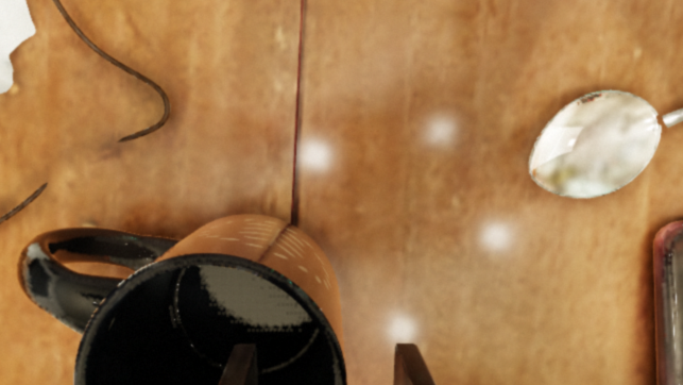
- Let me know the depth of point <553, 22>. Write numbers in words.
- two hundred fifty-three millimetres
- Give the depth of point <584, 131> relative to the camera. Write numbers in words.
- two hundred fifty-four millimetres
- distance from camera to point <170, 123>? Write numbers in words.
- two hundred fifty-three millimetres
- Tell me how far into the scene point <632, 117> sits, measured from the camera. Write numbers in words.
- two hundred fifty-five millimetres
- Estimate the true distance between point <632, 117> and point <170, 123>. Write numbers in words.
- two hundred seven millimetres
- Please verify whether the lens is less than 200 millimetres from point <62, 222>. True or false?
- false
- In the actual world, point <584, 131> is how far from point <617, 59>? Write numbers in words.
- thirty-six millimetres
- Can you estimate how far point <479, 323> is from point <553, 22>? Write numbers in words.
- one hundred forty-one millimetres
